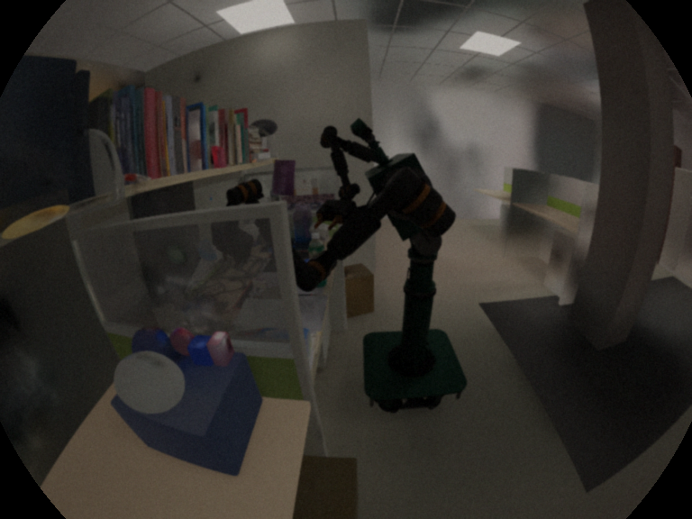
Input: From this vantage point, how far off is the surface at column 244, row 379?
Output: Maybe 0.451 m.
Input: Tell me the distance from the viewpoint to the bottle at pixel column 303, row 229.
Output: Maybe 1.513 m.
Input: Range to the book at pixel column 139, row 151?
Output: 0.477 m, roughly.
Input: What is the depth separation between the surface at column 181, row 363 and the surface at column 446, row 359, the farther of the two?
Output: Close to 0.811 m.
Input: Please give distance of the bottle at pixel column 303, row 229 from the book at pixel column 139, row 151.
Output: I'd say 1.074 m.
